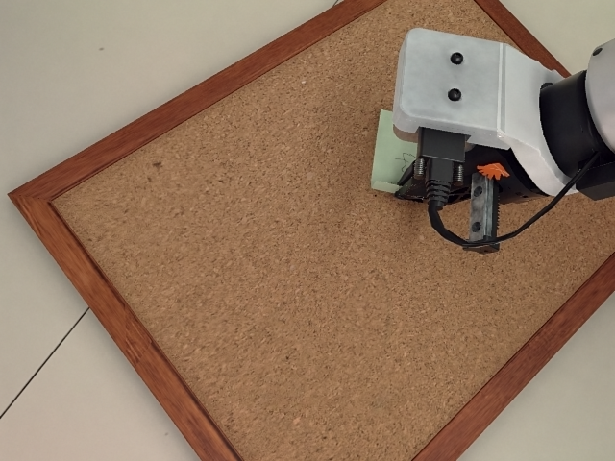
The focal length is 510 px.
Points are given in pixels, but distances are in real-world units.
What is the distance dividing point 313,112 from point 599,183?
7.89 inches

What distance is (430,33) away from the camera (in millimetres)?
238

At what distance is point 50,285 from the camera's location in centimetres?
31.4

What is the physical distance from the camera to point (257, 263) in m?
0.33

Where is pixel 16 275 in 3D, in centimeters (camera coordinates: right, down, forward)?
(-17.9, 2.8, 31.3)

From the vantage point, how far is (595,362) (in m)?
0.36

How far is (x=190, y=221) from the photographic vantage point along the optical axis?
32.8 centimetres

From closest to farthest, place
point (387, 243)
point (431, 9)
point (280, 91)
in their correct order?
1. point (387, 243)
2. point (280, 91)
3. point (431, 9)

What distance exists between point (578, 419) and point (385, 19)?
0.33 meters

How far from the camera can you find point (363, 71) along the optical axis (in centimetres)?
38.6

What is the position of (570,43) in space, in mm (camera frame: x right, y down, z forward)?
(233, -165, 449)

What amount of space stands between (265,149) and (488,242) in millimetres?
187

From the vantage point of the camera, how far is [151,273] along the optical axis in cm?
31.4

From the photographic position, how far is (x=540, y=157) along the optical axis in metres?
0.23

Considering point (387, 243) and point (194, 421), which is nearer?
point (194, 421)

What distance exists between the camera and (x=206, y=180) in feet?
1.11

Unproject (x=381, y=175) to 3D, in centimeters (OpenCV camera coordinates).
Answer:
(5.3, -3.9, 36.0)

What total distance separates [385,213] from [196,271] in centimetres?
13.4

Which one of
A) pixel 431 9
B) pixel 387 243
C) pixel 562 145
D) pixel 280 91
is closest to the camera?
pixel 562 145

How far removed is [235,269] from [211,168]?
0.235ft

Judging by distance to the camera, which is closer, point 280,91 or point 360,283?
point 360,283

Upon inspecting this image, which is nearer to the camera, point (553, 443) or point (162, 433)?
point (162, 433)

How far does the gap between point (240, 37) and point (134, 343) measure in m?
0.24
